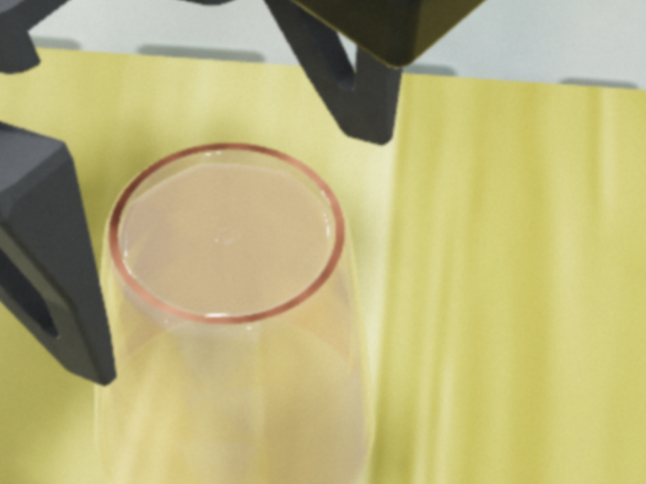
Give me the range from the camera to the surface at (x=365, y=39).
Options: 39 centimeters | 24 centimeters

39 centimeters

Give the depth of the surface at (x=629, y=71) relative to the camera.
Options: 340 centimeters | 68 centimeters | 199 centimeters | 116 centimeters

68 centimeters

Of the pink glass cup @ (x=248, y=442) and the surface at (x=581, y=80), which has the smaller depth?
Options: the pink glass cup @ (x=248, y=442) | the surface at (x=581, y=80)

the pink glass cup @ (x=248, y=442)

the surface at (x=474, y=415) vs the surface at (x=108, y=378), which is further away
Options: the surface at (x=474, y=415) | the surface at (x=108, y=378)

the surface at (x=474, y=415)

